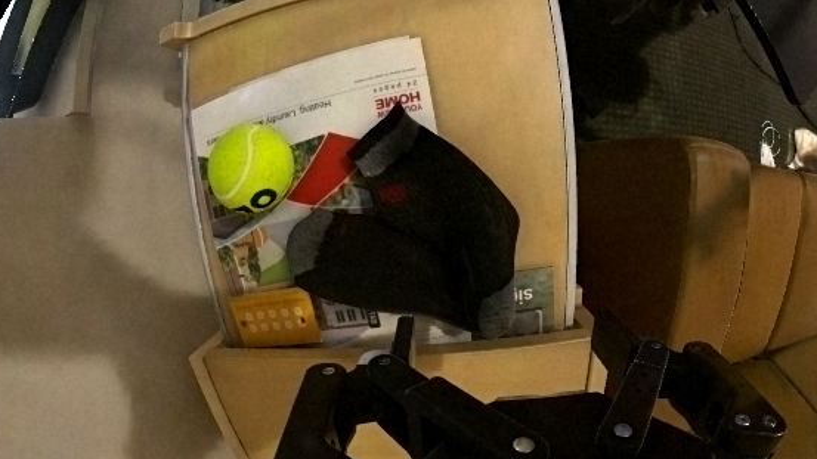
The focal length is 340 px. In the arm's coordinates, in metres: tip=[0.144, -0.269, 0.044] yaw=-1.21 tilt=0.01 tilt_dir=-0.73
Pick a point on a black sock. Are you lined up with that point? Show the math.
Black sock: at (423, 179)
Spot straight below the gripper: (486, 277)
Error right in the image ≈ -0.042 m
Error up in the image ≈ 0.066 m
Image right, in the arm's axes = (cos(yaw), sin(yaw)) = (cos(-1.21), sin(-1.21)) = (0.353, -0.936)
Image up, in the arm's axes = (-sin(yaw), cos(yaw)) = (0.936, 0.353)
Move = error right * image right + error up * image up = -0.042 * (0.353, -0.936) + 0.066 * (0.936, 0.353) = (0.047, 0.063) m
New position = tip + move = (0.144, -0.269) + (0.047, 0.063) = (0.191, -0.206) m
Distance to move = sqrt(0.047^2 + 0.063^2) = 0.079 m
Lined up (within 0.02 m)? 0.079 >= 0.02, so no
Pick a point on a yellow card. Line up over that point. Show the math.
Yellow card: at (294, 304)
Spot straight below the gripper: (486, 277)
Error right in the image ≈ -0.159 m
Error up in the image ≈ -0.036 m
Image right, in the arm's axes = (cos(yaw), sin(yaw)) = (cos(-1.21), sin(-1.21)) = (0.353, -0.936)
Image up, in the arm's axes = (-sin(yaw), cos(yaw)) = (0.936, 0.353)
Move = error right * image right + error up * image up = -0.159 * (0.353, -0.936) + (-0.036) * (0.936, 0.353) = (-0.090, 0.136) m
New position = tip + move = (0.144, -0.269) + (-0.090, 0.136) = (0.054, -0.133) m
Distance to move = sqrt((-0.090)^2 + 0.136^2) = 0.163 m
Already lined up (within 0.02 m)? 0.163 >= 0.02, so no
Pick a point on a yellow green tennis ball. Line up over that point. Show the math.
Yellow green tennis ball: at (243, 168)
Spot straight below the gripper: (486, 277)
Error right in the image ≈ -0.158 m
Error up in the image ≈ 0.082 m
Image right, in the arm's axes = (cos(yaw), sin(yaw)) = (cos(-1.21), sin(-1.21)) = (0.353, -0.936)
Image up, in the arm's axes = (-sin(yaw), cos(yaw)) = (0.936, 0.353)
Move = error right * image right + error up * image up = -0.158 * (0.353, -0.936) + 0.082 * (0.936, 0.353) = (0.021, 0.177) m
New position = tip + move = (0.144, -0.269) + (0.021, 0.177) = (0.165, -0.092) m
Distance to move = sqrt(0.021^2 + 0.177^2) = 0.178 m
Already lined up (within 0.02 m)? 0.178 >= 0.02, so no
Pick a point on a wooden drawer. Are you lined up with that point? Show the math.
Wooden drawer: at (494, 2)
Spot straight below the gripper: (486, 277)
Error right in the image ≈ 0.016 m
Error up in the image ≈ 0.216 m
Image right, in the arm's axes = (cos(yaw), sin(yaw)) = (cos(-1.21), sin(-1.21)) = (0.353, -0.936)
Image up, in the arm's axes = (-sin(yaw), cos(yaw)) = (0.936, 0.353)
Move = error right * image right + error up * image up = 0.016 * (0.353, -0.936) + 0.216 * (0.936, 0.353) = (0.208, 0.061) m
New position = tip + move = (0.144, -0.269) + (0.208, 0.061) = (0.352, -0.208) m
Distance to move = sqrt(0.208^2 + 0.061^2) = 0.217 m
Lined up (within 0.02 m)? 0.217 >= 0.02, so no
